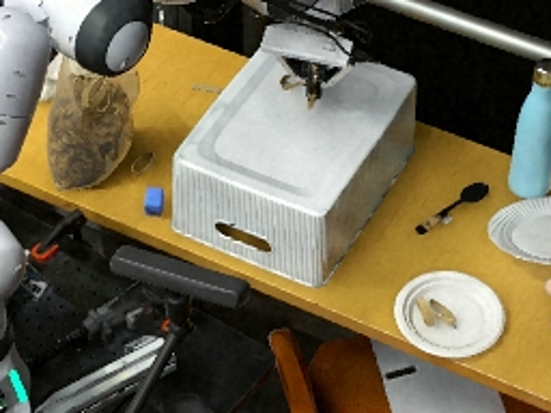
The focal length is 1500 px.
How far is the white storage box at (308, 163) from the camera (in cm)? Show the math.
True size: about 31.6 cm
Endpoints: (215, 101), (376, 208)
Apparent size = sqrt((376 - 215)^2 + (208 - 101)^2) = 193 px
Distance from the camera = focal length * true size / apparent size = 1500 * 31.6 / 193 = 245.6 cm
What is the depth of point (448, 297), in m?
2.381
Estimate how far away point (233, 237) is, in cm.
245.0
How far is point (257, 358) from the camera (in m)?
2.290
